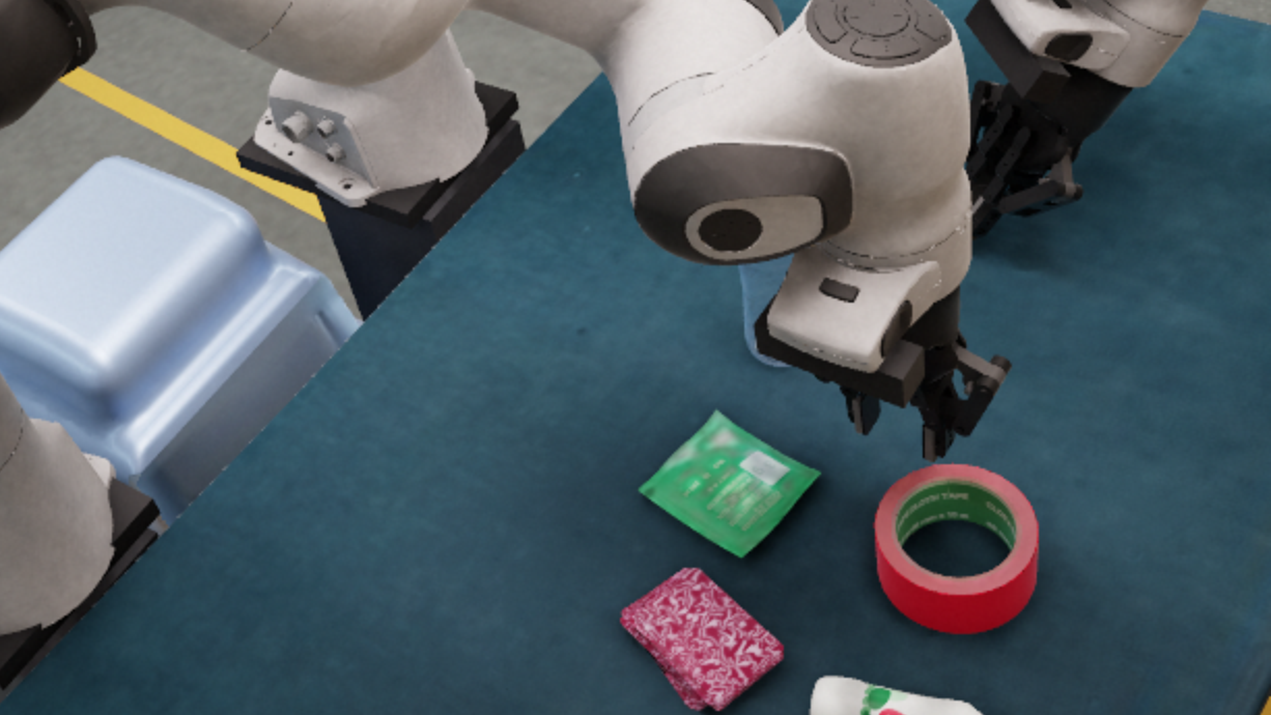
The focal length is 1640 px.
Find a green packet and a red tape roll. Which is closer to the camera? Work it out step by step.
Green packet: at (703, 479), depth ≈ 116.1 cm
Red tape roll: at (956, 602), depth ≈ 102.0 cm
Comparison: 102.0 < 116.1
Closer to the camera: red tape roll
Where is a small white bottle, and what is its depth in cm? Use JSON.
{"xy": [888, 709], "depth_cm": 98.3}
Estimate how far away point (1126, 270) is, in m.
1.227
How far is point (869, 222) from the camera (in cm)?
85.7
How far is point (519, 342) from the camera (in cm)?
129.9
